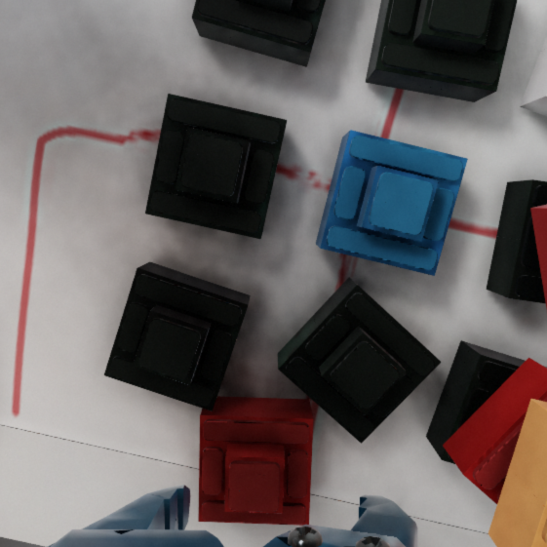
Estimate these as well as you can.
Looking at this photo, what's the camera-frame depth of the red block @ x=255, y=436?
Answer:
18.5 cm.
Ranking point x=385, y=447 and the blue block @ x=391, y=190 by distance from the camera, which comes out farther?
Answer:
Point x=385, y=447, I'd say.
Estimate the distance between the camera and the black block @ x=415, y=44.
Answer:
Somewhere near 17.6 cm.
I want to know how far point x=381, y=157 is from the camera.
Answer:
17.7 cm.
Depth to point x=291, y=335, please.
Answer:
20.4 cm, roughly.
